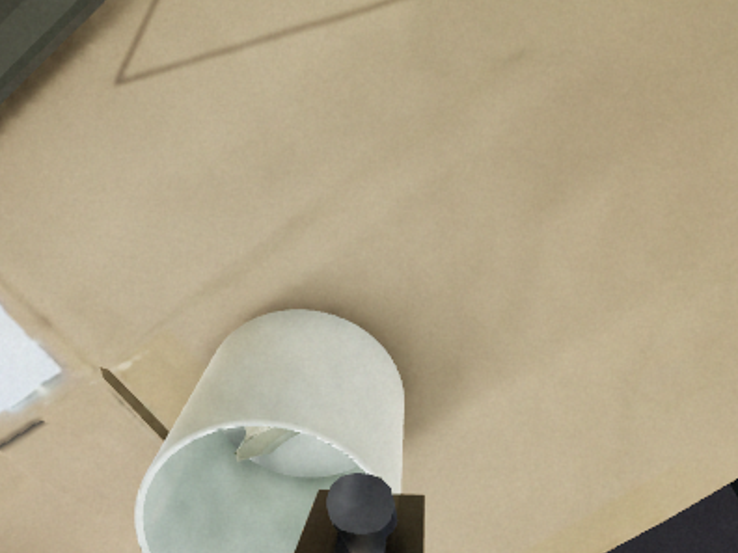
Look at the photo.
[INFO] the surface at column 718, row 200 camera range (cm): 29
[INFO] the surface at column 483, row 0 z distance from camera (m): 0.27
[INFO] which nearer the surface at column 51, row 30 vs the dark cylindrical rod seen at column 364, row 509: dark cylindrical rod seen at column 364, row 509
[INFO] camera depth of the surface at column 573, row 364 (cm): 32
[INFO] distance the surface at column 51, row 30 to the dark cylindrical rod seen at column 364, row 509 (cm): 15
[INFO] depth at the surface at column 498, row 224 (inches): 12
